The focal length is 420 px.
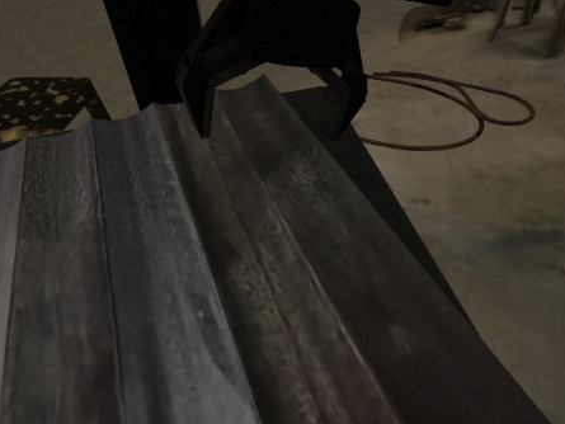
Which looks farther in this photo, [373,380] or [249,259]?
[249,259]

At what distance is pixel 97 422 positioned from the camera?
8.20 inches

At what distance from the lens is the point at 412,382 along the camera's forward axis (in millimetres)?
216

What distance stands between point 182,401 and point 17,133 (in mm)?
1016

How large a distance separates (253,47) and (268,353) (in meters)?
0.189

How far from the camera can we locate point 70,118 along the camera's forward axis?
3.506ft

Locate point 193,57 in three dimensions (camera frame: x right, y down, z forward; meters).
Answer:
(-0.060, -0.103, 0.276)

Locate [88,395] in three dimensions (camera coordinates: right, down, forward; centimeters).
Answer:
(-10.4, 9.8, 21.9)

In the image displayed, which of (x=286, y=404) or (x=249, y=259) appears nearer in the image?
(x=286, y=404)

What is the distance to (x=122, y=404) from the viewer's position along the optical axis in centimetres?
20.8

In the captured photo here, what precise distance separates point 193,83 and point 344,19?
0.366 ft

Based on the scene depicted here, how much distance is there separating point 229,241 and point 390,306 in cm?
11.3

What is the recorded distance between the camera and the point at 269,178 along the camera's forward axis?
1.077 feet

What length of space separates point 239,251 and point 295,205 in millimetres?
57

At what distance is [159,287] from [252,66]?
6.41 inches

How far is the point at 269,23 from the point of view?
26.6cm

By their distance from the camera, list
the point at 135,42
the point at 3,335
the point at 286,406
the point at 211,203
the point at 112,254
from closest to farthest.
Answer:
1. the point at 286,406
2. the point at 3,335
3. the point at 112,254
4. the point at 211,203
5. the point at 135,42

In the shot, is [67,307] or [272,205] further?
[272,205]

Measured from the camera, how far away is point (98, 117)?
3.919 ft

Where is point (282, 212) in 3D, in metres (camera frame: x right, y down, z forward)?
(0.000, 0.000, 0.297)

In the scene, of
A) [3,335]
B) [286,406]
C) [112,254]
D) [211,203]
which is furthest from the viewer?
[211,203]

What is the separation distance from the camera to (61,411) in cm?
21.5

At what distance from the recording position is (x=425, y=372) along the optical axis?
221 mm
